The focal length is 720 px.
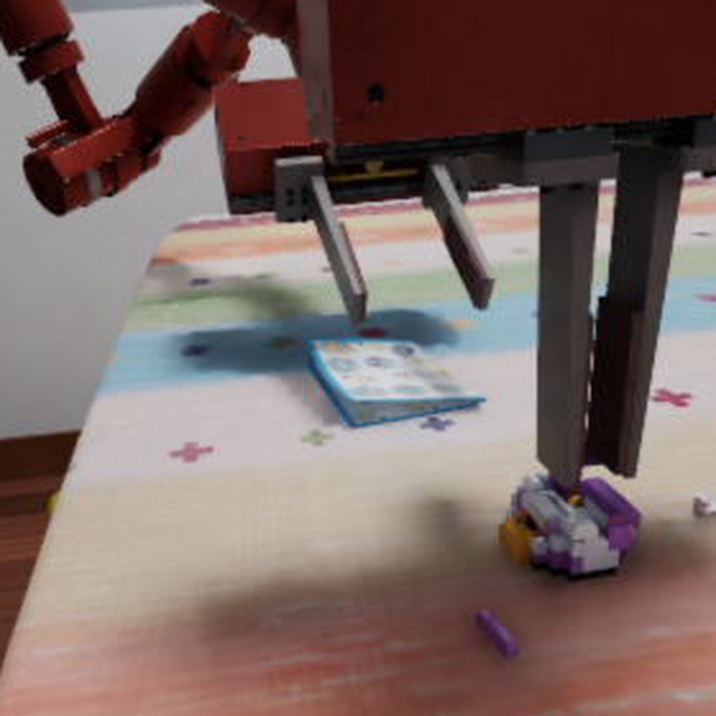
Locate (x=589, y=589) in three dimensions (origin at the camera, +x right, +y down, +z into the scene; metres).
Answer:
(0.073, 0.074, 0.232)

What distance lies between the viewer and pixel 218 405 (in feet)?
1.247

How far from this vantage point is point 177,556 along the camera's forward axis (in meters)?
0.253

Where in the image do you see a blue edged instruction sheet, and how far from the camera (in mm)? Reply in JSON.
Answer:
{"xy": [369, 389], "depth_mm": 367}

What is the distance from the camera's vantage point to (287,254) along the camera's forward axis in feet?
2.420

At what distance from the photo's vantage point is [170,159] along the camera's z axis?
166.6 centimetres

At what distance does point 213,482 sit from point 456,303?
0.289 m

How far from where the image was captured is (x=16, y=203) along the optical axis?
1630 mm

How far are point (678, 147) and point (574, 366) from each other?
64 millimetres

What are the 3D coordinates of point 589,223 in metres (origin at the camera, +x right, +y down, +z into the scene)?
(0.061, -0.036, 0.200)

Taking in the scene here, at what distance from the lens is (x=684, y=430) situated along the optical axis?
333mm

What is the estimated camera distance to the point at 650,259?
0.208 meters

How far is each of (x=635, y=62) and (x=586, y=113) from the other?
1.5 cm

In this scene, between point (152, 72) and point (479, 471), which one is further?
point (152, 72)

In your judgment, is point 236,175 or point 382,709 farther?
point 236,175

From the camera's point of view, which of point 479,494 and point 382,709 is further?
point 479,494

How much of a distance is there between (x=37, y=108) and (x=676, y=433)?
162.6 centimetres

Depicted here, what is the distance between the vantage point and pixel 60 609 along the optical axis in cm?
22.7
